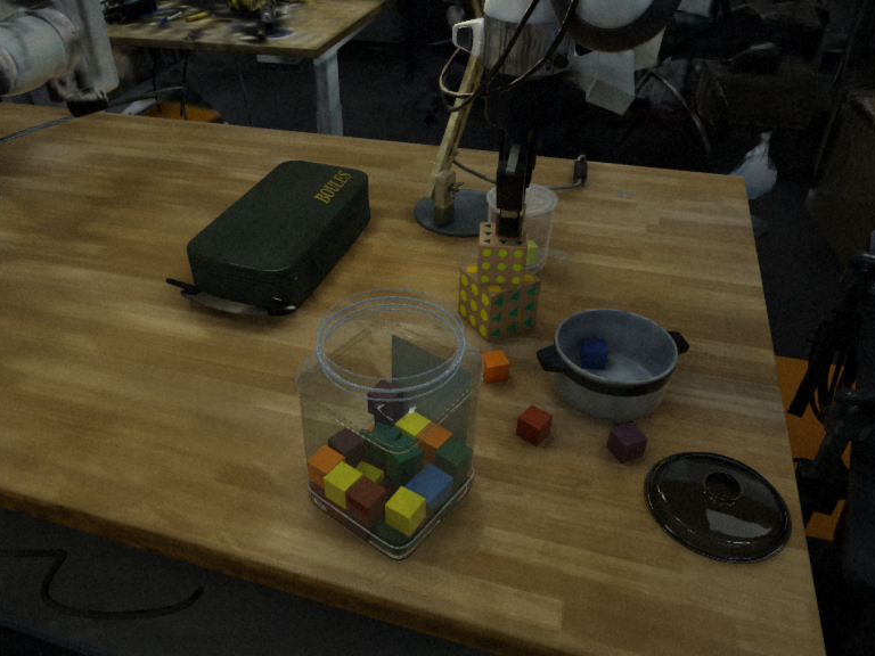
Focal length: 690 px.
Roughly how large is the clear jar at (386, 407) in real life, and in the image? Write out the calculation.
Actual span ≈ 22.5 cm
Edges: (374, 548), (397, 288)
Apparent span = √((397 − 374)² + (548 − 288)²) = 261 px
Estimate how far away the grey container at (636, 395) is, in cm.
68.4
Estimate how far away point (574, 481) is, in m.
0.665
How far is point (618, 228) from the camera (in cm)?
103.9
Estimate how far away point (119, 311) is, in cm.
91.1
